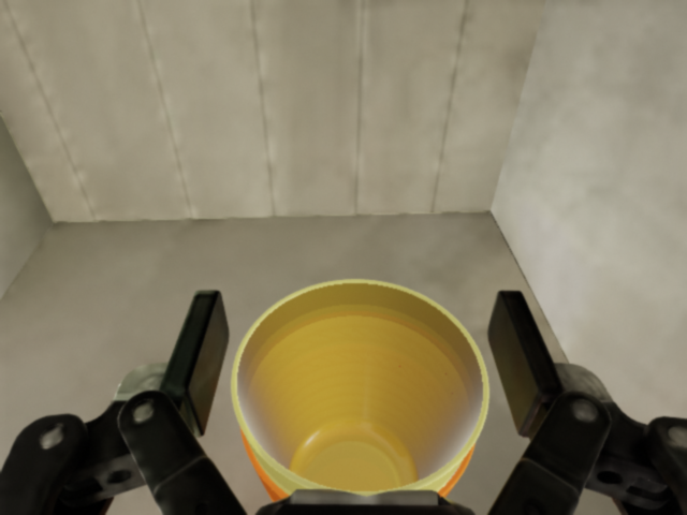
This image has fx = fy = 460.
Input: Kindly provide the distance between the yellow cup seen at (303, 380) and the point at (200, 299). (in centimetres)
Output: 6.7 centimetres
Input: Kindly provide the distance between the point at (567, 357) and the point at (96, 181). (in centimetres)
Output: 34.0 centimetres
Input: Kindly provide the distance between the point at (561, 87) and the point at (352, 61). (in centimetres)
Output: 12.6 centimetres
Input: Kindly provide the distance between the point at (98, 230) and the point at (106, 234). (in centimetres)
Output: 1.0 centimetres
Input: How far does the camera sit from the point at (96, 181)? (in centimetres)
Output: 34.1 centimetres
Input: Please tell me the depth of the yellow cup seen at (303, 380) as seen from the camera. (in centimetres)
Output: 18.6 centimetres
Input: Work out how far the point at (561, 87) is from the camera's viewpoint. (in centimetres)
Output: 26.6 centimetres
